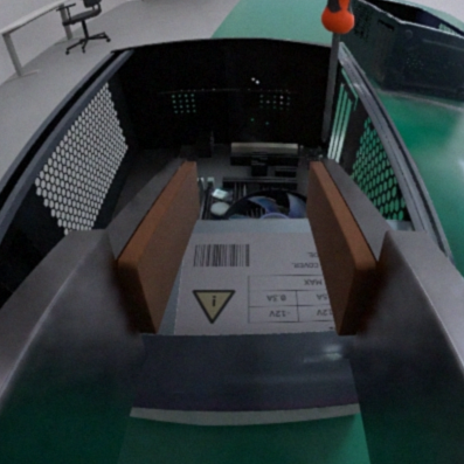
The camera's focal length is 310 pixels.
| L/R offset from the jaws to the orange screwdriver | Right 4 cm. |
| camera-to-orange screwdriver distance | 13 cm. |
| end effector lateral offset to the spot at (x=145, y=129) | Left 16 cm. |
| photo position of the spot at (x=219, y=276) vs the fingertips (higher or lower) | Lower. |
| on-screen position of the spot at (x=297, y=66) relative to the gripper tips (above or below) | Above. |
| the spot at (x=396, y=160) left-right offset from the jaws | Right 8 cm. |
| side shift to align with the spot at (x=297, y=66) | Right 4 cm. |
